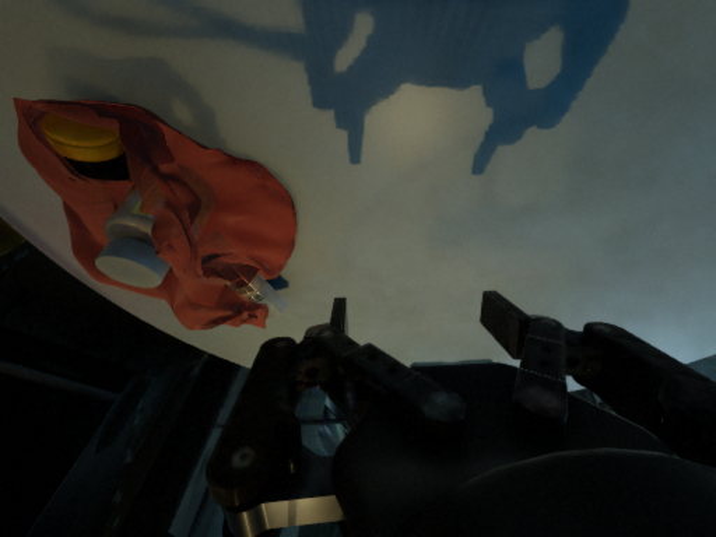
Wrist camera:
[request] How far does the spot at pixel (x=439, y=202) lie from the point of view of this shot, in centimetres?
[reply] 23.0 centimetres.
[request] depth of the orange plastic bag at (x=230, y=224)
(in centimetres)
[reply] 22.6 centimetres.
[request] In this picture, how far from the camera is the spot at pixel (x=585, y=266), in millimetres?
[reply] 264 millimetres.
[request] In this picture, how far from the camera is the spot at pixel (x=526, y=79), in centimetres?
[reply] 15.9 centimetres.
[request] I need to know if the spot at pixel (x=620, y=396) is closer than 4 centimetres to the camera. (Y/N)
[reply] N.
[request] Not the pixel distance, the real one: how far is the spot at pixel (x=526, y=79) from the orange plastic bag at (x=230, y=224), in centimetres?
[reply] 22.9 centimetres.
